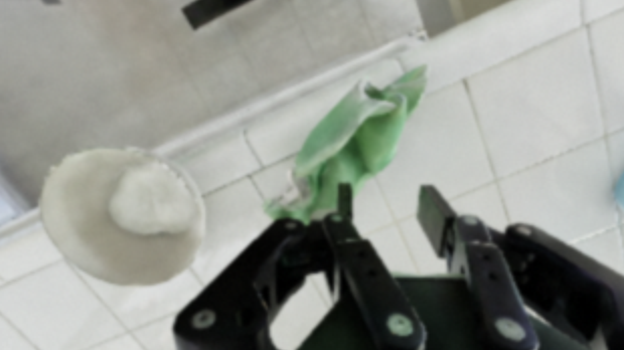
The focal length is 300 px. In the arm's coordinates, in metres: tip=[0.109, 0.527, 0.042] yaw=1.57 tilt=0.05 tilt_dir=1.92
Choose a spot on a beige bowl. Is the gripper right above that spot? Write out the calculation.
Beige bowl: at (83, 210)
Where the gripper would land: (370, 169)
Offset right in the picture ~ -0.245 m
Offset up in the picture ~ -0.055 m
Picture right, in the arm's axes = (cos(yaw), sin(yaw)) = (cos(1.57), sin(1.57)) = (0.001, 1.000)
Picture up, in the arm's axes = (-sin(yaw), cos(yaw)) = (-1.000, 0.001)
Move = offset right * picture right + offset up * picture up = -0.245 * (0.001, 1.000) + (-0.055) * (-1.000, 0.001) = (0.055, -0.245) m
Target = tip + move = (0.109, 0.527) + (0.055, -0.245) = (0.164, 0.282) m
Distance to move = sqrt(0.055**2 + (-0.245)**2) = 0.251 m
Lined up (within 0.02 m)? 0.251 >= 0.02, so no
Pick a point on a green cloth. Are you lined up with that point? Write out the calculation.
Green cloth: at (327, 151)
Where the gripper would land: (370, 169)
Offset right in the picture ~ -0.032 m
Offset up in the picture ~ 0.024 m
Picture right, in the arm's axes = (cos(yaw), sin(yaw)) = (cos(1.57), sin(1.57)) = (0.001, 1.000)
Picture up, in the arm's axes = (-sin(yaw), cos(yaw)) = (-1.000, 0.001)
Move = offset right * picture right + offset up * picture up = -0.032 * (0.001, 1.000) + 0.024 * (-1.000, 0.001) = (-0.024, -0.032) m
Target = tip + move = (0.109, 0.527) + (-0.024, -0.032) = (0.085, 0.495) m
Distance to move = sqrt((-0.024)**2 + (-0.032)**2) = 0.040 m
Lined up (within 0.02 m)? 0.040 >= 0.02, so no
